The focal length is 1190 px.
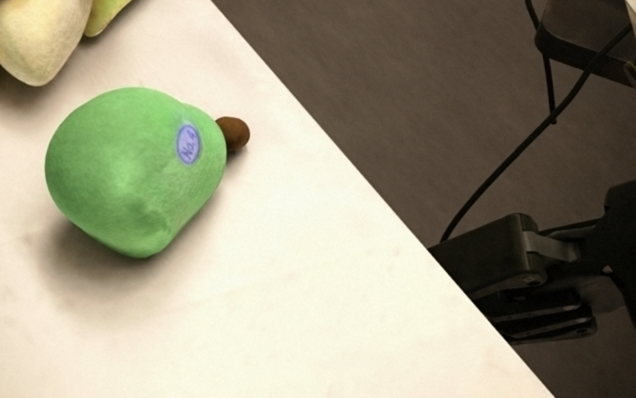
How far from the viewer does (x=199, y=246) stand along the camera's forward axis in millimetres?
466

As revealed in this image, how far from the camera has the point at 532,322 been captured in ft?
1.864

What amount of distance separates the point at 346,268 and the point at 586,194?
4.367ft

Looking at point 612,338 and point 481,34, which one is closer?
point 612,338

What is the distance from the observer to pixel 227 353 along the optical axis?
435mm

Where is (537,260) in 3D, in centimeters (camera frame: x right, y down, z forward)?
(9.2, 2.6, 50.1)

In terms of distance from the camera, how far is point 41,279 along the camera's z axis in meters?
0.446

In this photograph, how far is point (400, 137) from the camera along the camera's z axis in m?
1.773

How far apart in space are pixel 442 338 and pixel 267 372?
0.069m

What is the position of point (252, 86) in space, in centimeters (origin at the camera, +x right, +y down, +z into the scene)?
(-2.9, -5.0, 52.9)

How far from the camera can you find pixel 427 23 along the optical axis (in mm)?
1956

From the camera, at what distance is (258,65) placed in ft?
1.768

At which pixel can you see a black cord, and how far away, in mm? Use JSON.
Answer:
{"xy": [553, 113], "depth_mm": 790}

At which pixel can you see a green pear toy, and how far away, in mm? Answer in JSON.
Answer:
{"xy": [117, 160], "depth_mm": 414}

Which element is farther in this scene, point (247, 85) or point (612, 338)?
point (612, 338)

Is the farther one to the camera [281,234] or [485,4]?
[485,4]

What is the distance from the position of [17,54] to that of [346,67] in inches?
54.98

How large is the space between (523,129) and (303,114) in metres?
1.336

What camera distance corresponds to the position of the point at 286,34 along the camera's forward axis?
6.212 ft
